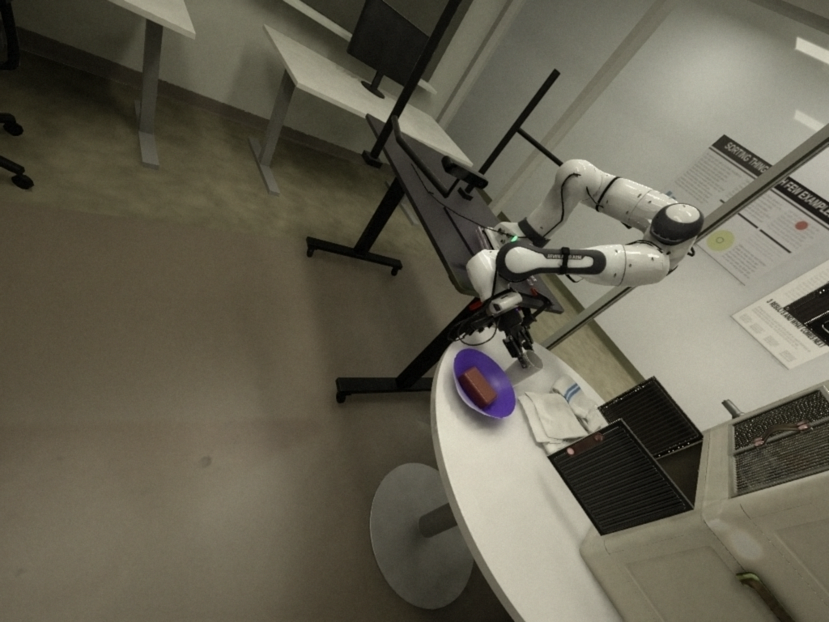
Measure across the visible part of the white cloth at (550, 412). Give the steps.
Actual span ≈ 14.7 cm
Edge pixels: (542, 392), (563, 441)
Span in pixels = √((563 − 542)² + (441 − 392)²) = 53 px
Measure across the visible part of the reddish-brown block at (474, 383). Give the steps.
Actual span ≈ 9.8 cm
Edge pixels: (465, 371), (489, 403)
Span in pixels = √((489 − 465)² + (403 − 371)²) = 40 px
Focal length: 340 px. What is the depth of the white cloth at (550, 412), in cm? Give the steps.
Depth = focal length × actual span ÷ span in pixels = 340 × 14.7 ÷ 53 = 94.3 cm
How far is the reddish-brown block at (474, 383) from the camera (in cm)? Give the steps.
Depth = focal length × actual span ÷ span in pixels = 340 × 9.8 ÷ 40 = 83.3 cm
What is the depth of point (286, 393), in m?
1.413
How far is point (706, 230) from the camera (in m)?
1.892
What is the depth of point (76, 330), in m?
1.147
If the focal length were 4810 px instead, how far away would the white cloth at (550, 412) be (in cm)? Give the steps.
Depth = focal length × actual span ÷ span in pixels = 4810 × 14.7 ÷ 53 = 1334.1 cm
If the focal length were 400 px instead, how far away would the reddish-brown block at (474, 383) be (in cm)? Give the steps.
Depth = focal length × actual span ÷ span in pixels = 400 × 9.8 ÷ 40 = 98.0 cm
